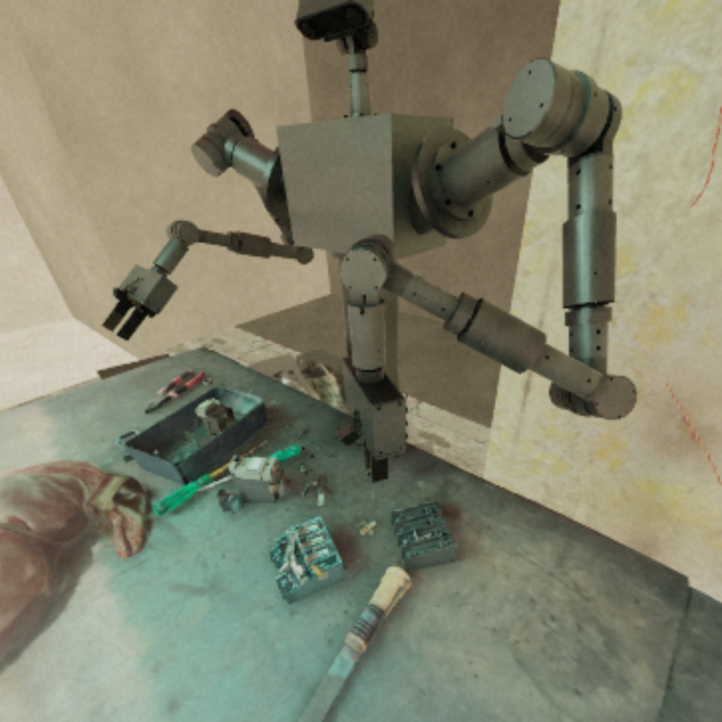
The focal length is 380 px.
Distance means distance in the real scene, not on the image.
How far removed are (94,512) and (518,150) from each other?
2.664ft

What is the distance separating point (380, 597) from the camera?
1.338ft

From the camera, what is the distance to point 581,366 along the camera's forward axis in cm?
46.4

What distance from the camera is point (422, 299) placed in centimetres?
47.3

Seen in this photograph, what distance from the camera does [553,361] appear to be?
1.513 ft

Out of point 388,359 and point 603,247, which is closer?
point 603,247

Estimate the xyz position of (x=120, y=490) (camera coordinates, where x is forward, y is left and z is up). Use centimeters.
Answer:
(62.1, 38.9, -21.8)

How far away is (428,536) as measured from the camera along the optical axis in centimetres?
47.5

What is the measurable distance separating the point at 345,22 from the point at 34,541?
2.958ft

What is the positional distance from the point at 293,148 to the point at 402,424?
627 mm

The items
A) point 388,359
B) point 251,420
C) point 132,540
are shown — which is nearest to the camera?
point 132,540

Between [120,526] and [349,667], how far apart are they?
0.41 m

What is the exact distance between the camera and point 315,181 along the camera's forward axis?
2.673ft

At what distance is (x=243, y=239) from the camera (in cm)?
115.0

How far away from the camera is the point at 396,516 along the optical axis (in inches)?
20.86

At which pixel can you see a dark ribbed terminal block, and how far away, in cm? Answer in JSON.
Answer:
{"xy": [424, 553], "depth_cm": 45.4}

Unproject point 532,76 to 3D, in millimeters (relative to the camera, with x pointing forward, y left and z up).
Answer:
(474, -198, 313)

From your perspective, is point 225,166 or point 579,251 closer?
point 579,251
